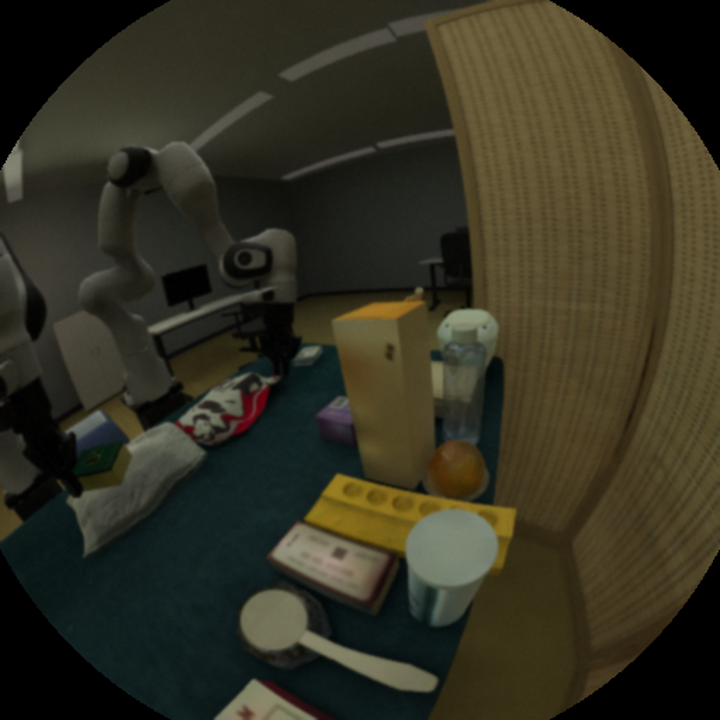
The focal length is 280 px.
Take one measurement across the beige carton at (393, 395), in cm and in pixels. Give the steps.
True size ≈ 9.9 cm
Opposite edges: (348, 399), (432, 392)
Apparent size = √((432 - 348)² + (399 - 392)²) = 84 px
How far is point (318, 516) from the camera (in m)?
0.29
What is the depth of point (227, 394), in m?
0.54
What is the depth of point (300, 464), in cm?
39.6
